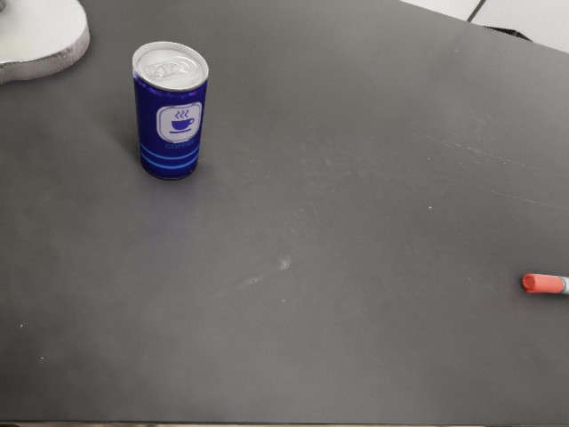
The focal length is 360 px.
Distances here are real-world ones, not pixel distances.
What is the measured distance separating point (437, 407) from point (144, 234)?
10.74 inches

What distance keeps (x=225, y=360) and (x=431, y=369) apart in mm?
172

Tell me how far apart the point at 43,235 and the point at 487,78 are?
670 millimetres

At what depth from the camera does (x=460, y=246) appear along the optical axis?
15.17 inches

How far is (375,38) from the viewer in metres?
0.577

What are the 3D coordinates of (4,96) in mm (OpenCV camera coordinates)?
(-255, -107, 329)

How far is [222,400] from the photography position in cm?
24.7

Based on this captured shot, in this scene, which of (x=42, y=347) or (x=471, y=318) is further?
(x=471, y=318)

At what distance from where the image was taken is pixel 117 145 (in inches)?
13.16

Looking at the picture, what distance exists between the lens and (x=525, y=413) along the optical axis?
304 mm

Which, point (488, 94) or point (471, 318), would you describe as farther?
point (488, 94)

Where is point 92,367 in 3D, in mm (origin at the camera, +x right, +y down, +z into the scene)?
(-126, 101, 237)

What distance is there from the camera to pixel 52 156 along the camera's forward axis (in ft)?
1.017

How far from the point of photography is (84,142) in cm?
32.6

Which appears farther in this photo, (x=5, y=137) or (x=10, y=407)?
(x=5, y=137)

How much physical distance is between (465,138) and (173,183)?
0.395 m

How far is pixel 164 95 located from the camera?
0.819 ft

